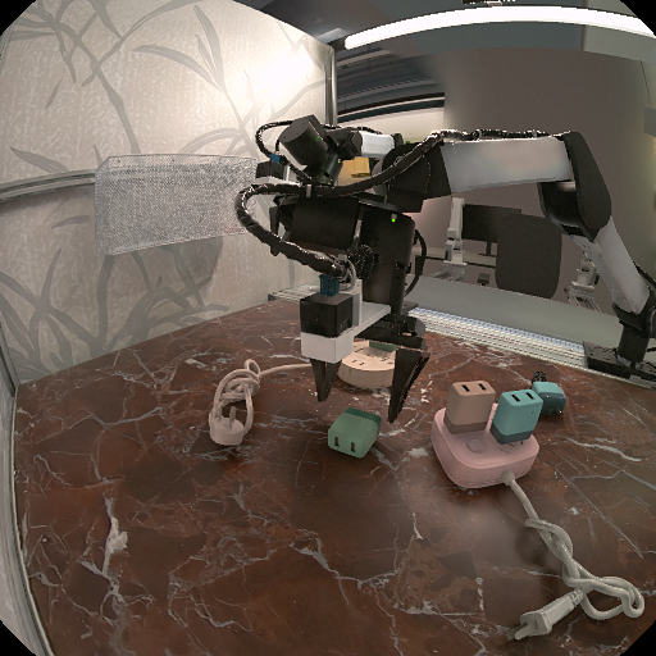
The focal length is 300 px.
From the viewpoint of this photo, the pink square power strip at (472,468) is 216 mm away.
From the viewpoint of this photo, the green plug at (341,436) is 276 mm away.
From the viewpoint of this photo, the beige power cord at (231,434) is 269 mm away.
